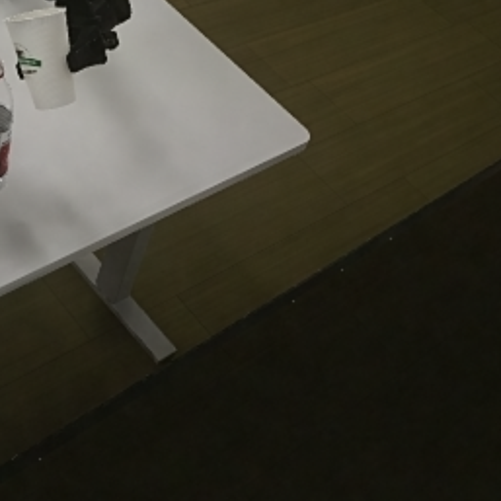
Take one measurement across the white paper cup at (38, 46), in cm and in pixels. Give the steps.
Physical size: about 13.8 cm
Edge pixels: (34, 11), (46, 109)
Size in pixels = sqrt((46 - 34)^2 + (109 - 11)^2) = 99 px
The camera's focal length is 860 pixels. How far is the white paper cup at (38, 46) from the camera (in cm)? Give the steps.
Depth = focal length * physical size / size in pixels = 860 * 13.8 / 99 = 119.9 cm
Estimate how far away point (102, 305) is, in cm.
219.8
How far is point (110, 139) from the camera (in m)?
1.496
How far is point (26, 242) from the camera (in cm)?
130.3
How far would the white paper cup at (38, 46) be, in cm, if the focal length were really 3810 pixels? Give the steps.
Depth = focal length * physical size / size in pixels = 3810 * 13.8 / 99 = 531.1 cm
